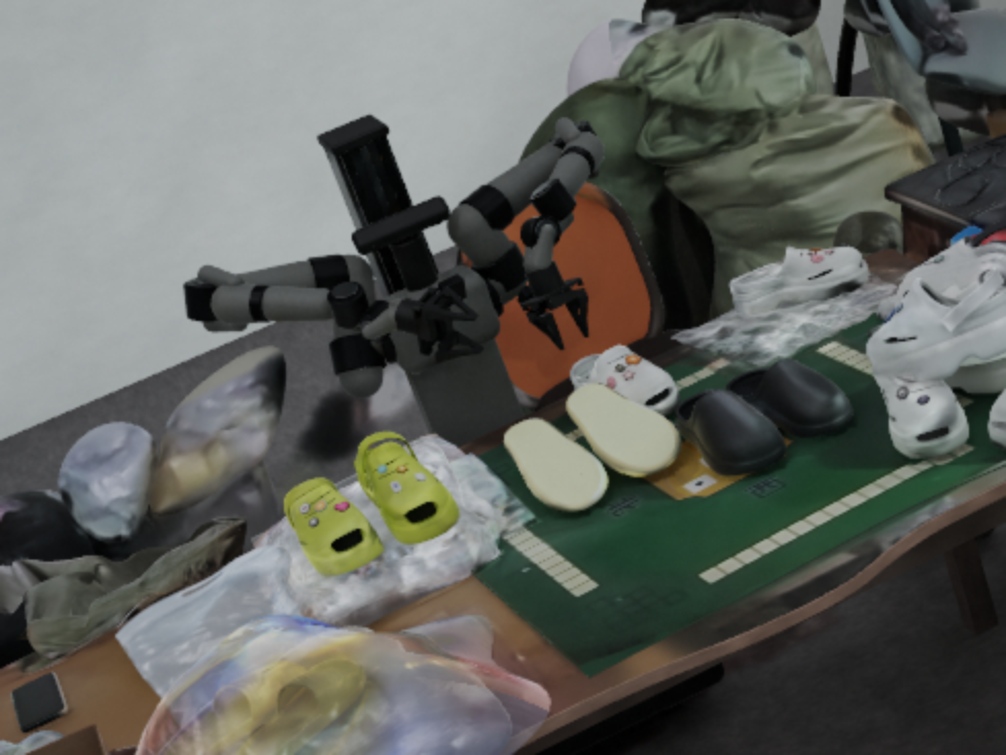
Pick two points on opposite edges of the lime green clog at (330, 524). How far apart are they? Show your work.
Real size ≈ 10.8 cm
Edge pixels: (299, 540), (359, 510)
Size in the image = sqrt((359 - 299)^2 + (540 - 510)^2) = 67 px
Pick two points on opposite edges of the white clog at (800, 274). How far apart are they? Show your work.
Real size ≈ 25.2 cm
Edge pixels: (730, 289), (866, 261)
Size in the image = sqrt((866 - 730)^2 + (289 - 261)^2) = 139 px
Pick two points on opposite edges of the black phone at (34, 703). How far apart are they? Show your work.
Real size ≈ 7.8 cm
Edge pixels: (14, 713), (61, 692)
Size in the image = sqrt((61 - 14)^2 + (713 - 692)^2) = 51 px
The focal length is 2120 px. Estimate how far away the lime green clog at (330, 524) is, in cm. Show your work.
Distance = focal length * real size / size in the image = 2120 * 10.8 / 67 = 341.7 cm
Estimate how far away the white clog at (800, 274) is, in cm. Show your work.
Distance = focal length * real size / size in the image = 2120 * 25.2 / 139 = 384.3 cm
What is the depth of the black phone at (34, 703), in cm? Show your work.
Distance = focal length * real size / size in the image = 2120 * 7.8 / 51 = 324.2 cm
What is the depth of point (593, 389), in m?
3.54
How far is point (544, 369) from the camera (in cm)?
464.3
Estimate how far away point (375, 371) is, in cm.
379.5
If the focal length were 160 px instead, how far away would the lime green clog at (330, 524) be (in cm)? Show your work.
Distance = focal length * real size / size in the image = 160 * 10.8 / 67 = 25.8 cm
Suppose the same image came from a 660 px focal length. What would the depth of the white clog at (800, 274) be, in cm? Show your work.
Distance = focal length * real size / size in the image = 660 * 25.2 / 139 = 119.7 cm
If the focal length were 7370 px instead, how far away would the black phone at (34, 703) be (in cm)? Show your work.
Distance = focal length * real size / size in the image = 7370 * 7.8 / 51 = 1127.2 cm
